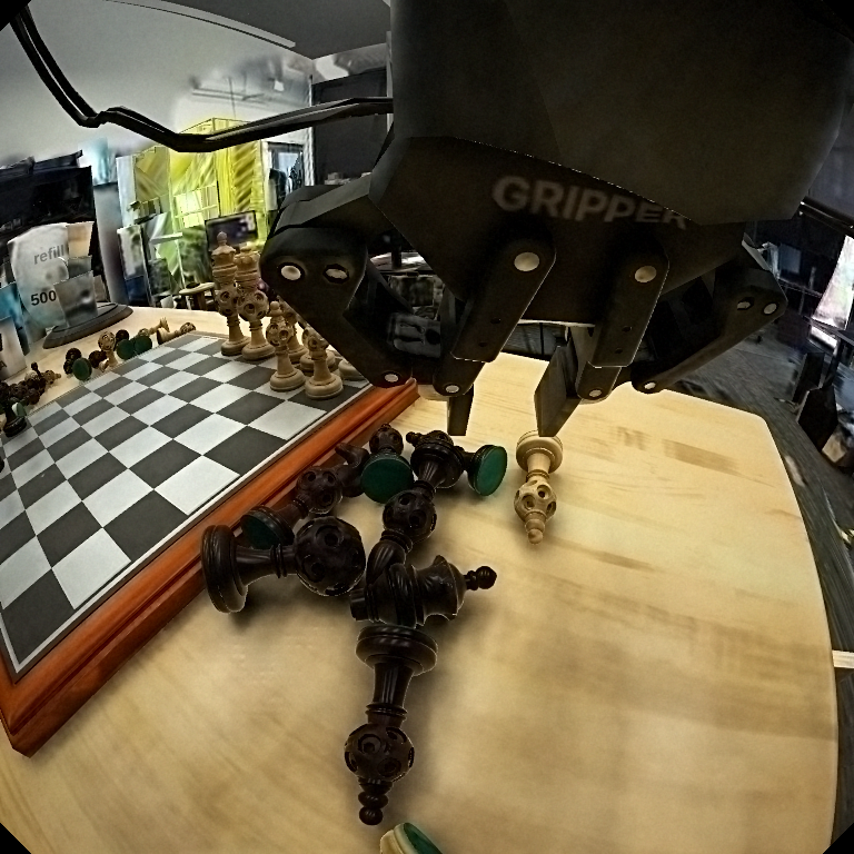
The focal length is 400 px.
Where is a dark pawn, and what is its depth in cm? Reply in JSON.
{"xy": [381, 764], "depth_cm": 8.8}
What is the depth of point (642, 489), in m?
0.22
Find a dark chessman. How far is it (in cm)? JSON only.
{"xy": [399, 523], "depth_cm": 17.8}
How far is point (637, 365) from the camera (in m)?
0.12
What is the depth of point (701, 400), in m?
0.32
